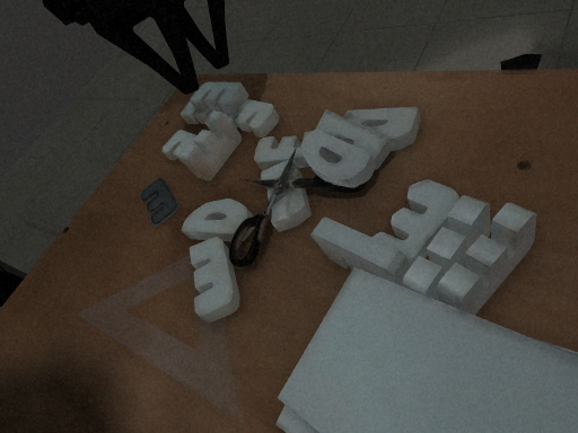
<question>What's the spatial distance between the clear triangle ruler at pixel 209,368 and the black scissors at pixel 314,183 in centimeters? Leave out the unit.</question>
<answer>15.9</answer>
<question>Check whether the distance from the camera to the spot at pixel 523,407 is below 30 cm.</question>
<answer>yes</answer>
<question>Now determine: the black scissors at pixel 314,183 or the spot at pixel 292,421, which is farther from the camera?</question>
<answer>black scissors at pixel 314,183</answer>
